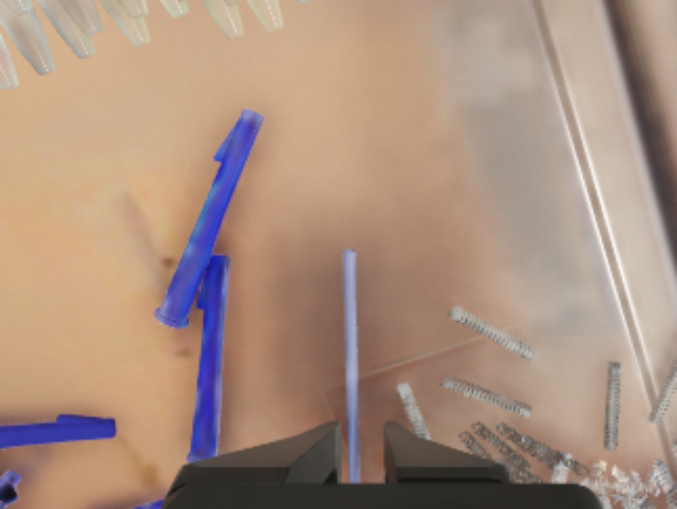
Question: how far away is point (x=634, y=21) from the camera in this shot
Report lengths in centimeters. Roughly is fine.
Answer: 18

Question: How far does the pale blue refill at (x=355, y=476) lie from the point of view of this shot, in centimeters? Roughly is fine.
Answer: 22

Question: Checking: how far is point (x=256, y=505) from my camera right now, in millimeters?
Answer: 127

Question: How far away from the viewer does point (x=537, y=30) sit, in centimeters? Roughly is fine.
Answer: 19

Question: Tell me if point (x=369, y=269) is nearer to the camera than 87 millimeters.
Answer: no

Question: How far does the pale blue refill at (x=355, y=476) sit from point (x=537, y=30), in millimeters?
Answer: 122

